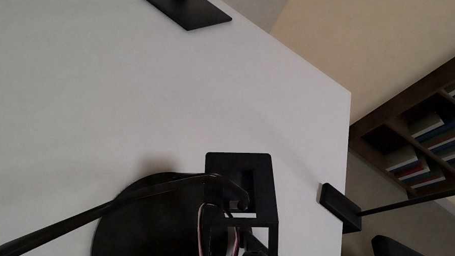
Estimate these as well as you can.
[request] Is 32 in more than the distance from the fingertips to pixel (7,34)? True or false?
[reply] True.
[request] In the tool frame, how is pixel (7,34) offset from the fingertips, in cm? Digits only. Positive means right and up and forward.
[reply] (-28.5, 23.5, 3.9)
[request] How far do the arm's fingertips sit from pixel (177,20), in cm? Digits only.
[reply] 43.9
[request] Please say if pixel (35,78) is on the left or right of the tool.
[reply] left
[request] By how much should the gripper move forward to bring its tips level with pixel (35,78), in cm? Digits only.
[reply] 1.8
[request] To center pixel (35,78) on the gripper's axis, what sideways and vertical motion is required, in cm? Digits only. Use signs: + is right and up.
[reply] (-22.6, 17.2)
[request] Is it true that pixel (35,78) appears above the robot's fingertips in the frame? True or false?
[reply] True.
